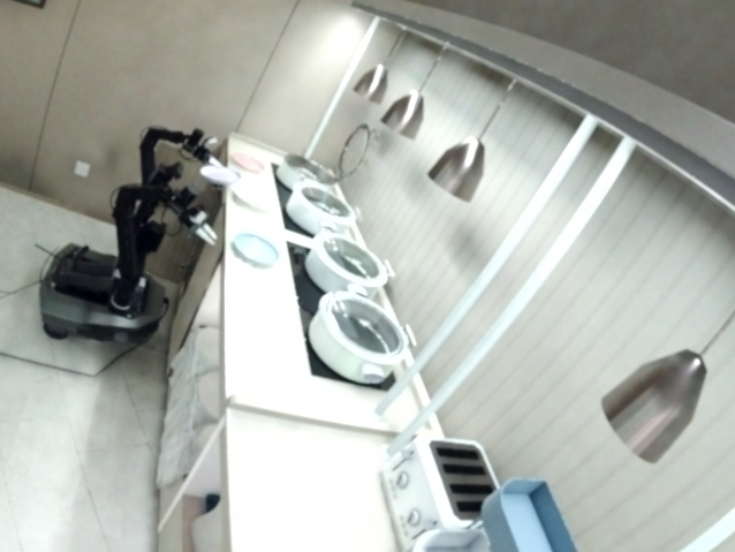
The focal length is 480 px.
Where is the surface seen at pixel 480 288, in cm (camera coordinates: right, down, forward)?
(29.6, 3.4, 123.3)

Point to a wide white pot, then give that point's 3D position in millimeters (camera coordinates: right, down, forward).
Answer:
(362, 270), at (-20, -23, 1896)

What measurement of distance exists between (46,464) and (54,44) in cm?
229.8

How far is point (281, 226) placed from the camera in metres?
2.147

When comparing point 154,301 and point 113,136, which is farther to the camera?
point 113,136

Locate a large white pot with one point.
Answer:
[377, 337]

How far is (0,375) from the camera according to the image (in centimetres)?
165.2

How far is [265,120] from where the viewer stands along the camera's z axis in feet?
9.220

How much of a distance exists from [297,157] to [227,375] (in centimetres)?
174.6

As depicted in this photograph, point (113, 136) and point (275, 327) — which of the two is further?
point (113, 136)

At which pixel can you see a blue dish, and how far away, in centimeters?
[255,249], 185.4 centimeters

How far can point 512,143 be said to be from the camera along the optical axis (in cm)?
162.5

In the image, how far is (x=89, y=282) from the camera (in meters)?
2.036

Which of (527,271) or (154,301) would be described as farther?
(154,301)

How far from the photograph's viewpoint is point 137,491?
5.494ft

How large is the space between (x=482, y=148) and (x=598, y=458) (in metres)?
0.979

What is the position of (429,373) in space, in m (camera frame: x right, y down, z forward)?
(0.221, 0.346, 1.678)

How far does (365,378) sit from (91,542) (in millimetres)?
1203

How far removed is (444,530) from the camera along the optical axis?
2.867 ft

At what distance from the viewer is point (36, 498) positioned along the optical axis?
137.5cm
